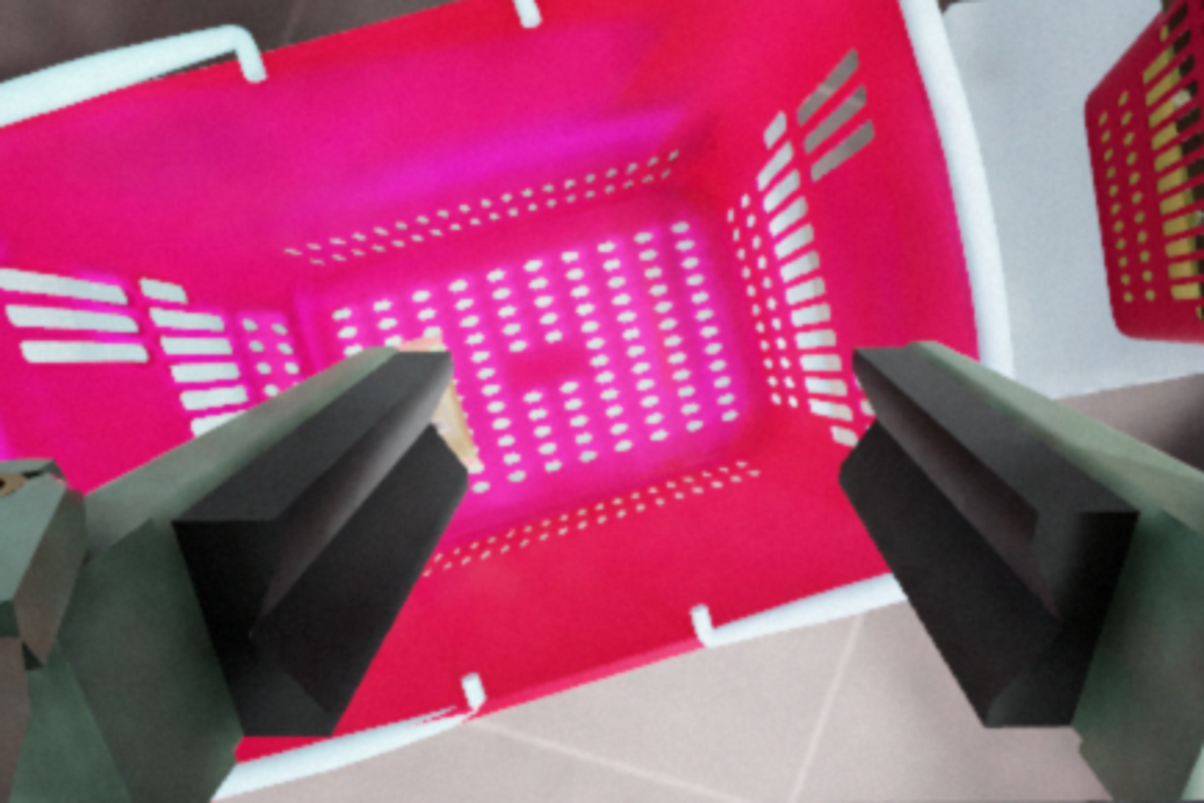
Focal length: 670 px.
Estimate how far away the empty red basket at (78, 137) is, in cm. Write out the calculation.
Real span ≈ 25.0 cm
Edges: (374, 22), (571, 688)
Apparent span = √((571 − 374)² + (688 − 22)²) = 695 px
Distance from the camera = focal length × real span / apparent span = 670 × 25.0 / 695 = 24.1 cm
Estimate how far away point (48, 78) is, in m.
0.213
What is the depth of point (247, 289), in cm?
37.9
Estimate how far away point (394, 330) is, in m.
0.429
